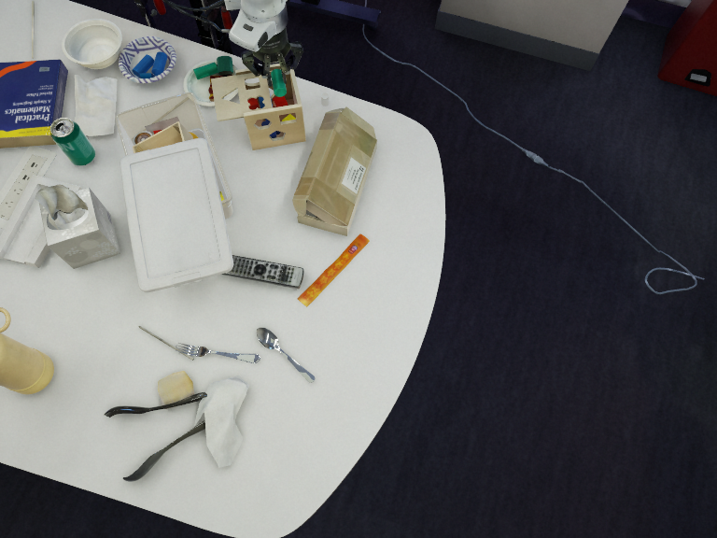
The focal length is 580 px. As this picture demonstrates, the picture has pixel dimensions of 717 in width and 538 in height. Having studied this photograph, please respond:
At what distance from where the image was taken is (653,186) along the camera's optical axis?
2.334 meters

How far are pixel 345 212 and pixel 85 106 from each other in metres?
0.748

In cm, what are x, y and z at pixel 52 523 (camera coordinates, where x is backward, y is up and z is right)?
(-182.8, -79.6, -95.7)

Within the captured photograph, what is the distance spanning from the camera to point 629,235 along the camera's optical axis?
7.374 feet

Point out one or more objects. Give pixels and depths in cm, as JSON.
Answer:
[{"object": "tissue box", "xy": [93, 233], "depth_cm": 125.7}, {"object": "remote control", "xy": [238, 271], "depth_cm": 133.4}, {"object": "white bin lid", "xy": [195, 240], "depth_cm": 125.8}, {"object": "orange strip", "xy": [306, 300], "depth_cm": 132.8}]

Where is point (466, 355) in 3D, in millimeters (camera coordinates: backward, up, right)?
(-2056, -304, 380)

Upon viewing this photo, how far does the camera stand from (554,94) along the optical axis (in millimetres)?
2502

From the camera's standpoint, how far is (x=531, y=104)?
2481 mm

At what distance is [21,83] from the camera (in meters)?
1.498

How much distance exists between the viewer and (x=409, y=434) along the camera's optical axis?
6.394 feet

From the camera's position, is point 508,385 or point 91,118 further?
point 508,385

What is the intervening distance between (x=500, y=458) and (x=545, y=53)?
1716 mm

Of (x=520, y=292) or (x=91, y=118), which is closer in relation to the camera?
(x=91, y=118)

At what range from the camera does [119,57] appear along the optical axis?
5.070ft

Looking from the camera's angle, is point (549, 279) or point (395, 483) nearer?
point (395, 483)

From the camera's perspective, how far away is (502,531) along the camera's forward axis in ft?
6.035

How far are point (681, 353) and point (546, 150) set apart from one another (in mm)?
925

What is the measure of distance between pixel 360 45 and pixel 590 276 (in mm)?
1391
